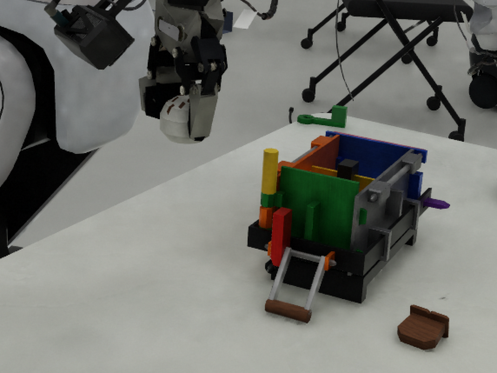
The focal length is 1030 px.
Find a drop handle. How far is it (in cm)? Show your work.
Position in the image: (301, 311)
Endpoints: (286, 317), (305, 253)
Size in the image = √((305 - 286)² + (317 - 253)²) = 67 px
True size ≈ 6.5 cm
Depth = focal length · true size / size in the image = 1030 · 6.5 / 67 = 99.9 cm
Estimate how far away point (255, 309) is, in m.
1.001
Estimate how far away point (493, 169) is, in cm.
144.4
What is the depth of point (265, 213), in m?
1.031
